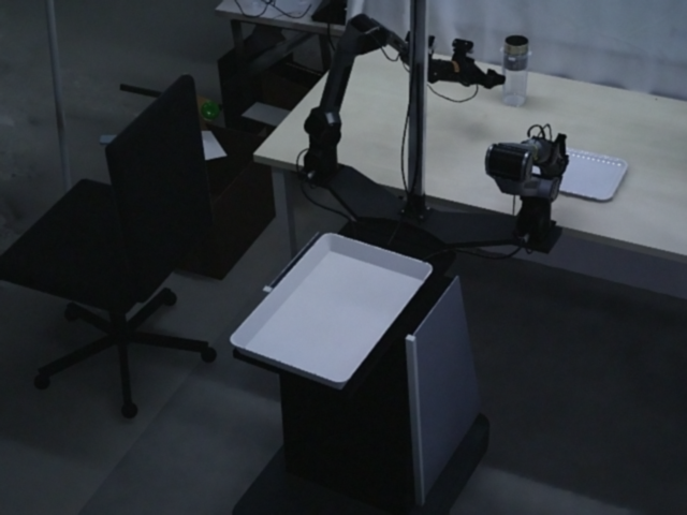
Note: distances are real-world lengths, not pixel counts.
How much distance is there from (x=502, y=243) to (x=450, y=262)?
0.143m

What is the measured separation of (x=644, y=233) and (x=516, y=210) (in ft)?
1.073

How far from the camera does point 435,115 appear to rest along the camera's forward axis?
12.303 ft

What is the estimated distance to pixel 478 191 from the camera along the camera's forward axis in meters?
3.451

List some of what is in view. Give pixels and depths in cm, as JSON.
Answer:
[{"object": "clear plastic pitcher", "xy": [510, 62], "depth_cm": 367.5}]

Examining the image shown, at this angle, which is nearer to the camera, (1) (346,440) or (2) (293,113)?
(1) (346,440)

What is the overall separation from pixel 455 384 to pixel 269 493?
1.875ft

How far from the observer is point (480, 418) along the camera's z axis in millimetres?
3673

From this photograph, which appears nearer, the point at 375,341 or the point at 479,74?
the point at 375,341

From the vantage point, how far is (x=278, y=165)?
3622mm

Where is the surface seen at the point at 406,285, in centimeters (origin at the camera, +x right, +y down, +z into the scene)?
(15.0, 6.8, 313.1)

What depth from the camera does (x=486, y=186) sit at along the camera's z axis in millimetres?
3468

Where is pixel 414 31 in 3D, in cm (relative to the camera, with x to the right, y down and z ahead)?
(16.3, -51.6, 299.9)

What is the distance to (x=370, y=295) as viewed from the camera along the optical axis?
122.27 inches

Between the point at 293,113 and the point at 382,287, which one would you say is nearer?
the point at 382,287

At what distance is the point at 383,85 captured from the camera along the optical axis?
3.892 metres

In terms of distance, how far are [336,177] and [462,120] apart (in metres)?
0.475

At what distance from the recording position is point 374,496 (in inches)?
133.92
